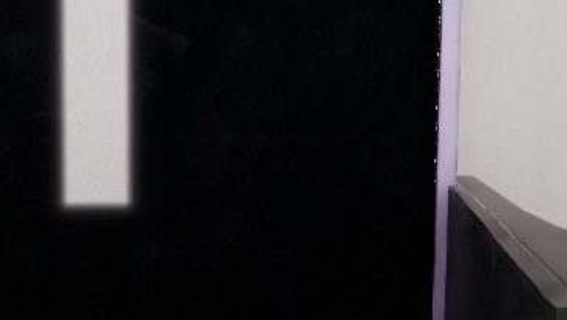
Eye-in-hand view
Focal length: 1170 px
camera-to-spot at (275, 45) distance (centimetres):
18
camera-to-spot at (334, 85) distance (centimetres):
18
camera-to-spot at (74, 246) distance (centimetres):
18
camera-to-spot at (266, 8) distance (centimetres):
17
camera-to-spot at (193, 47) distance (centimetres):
18
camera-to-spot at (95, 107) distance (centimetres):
18
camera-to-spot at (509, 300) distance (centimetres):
14
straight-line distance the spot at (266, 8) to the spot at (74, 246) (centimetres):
5
